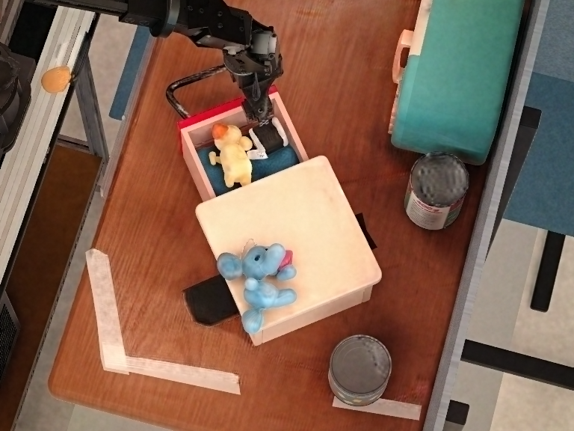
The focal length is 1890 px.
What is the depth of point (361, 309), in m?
2.018
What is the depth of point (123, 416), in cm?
199.1
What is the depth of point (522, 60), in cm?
188.8
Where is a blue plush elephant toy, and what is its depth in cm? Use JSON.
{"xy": [268, 262], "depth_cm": 188.5}
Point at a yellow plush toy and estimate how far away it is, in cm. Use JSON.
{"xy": [242, 167], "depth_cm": 198.2}
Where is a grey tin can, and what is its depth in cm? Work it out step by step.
Location: (371, 358)
Edges: (329, 363), (388, 377)
Span in the image = √((388 - 329)² + (377 - 363)²) = 61 px
Real span ≈ 6.2 cm
Depth = focal length × real span / span in the image = 1890 × 6.2 / 61 = 192.1 cm
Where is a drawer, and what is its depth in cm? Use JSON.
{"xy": [228, 112], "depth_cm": 199.7}
